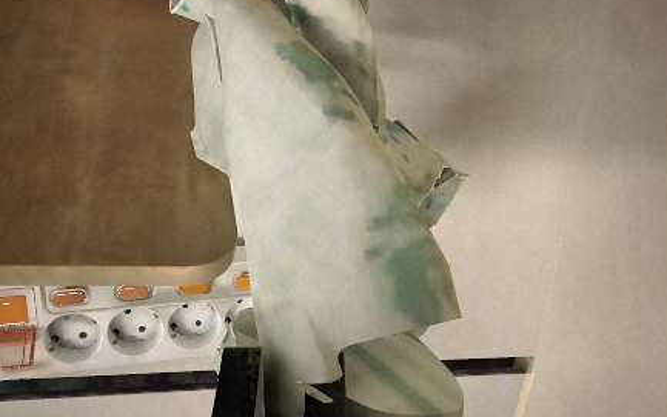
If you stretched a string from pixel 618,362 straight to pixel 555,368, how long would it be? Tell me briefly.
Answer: Somewhere around 0.078 m.
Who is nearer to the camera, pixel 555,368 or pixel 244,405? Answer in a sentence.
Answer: Pixel 244,405 sits closer.
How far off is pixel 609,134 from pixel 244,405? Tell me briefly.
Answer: Just about 0.525 m.
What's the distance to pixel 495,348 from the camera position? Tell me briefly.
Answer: About 0.596 m from the camera.
